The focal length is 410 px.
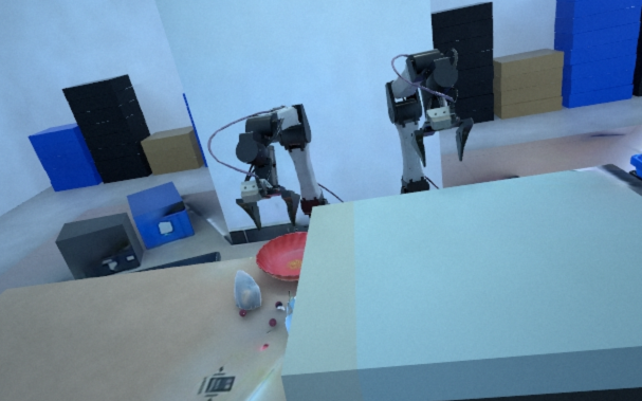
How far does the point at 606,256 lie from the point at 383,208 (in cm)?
41.8

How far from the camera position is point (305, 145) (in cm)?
125.9

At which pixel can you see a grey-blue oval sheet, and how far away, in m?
(246, 287), 1.112 m

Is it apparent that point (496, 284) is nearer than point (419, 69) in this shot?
Yes

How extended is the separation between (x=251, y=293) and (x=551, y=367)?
2.531 ft

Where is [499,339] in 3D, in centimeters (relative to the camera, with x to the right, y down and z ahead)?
(22.9, 17.8, 52.3)

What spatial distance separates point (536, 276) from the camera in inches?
24.27

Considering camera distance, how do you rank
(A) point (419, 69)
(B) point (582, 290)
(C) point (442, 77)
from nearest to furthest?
1. (B) point (582, 290)
2. (C) point (442, 77)
3. (A) point (419, 69)

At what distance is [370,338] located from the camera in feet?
1.85

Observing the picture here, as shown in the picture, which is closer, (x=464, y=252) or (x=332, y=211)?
(x=464, y=252)

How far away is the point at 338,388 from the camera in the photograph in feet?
1.76

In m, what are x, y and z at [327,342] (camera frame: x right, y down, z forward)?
(0.009, 0.200, 0.573)

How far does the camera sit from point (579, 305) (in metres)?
0.55

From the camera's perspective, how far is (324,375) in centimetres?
52.9

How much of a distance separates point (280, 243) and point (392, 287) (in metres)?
0.74

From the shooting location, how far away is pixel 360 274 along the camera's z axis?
2.311 feet

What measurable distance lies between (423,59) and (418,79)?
5.0cm

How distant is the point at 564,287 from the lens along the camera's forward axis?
0.59 metres
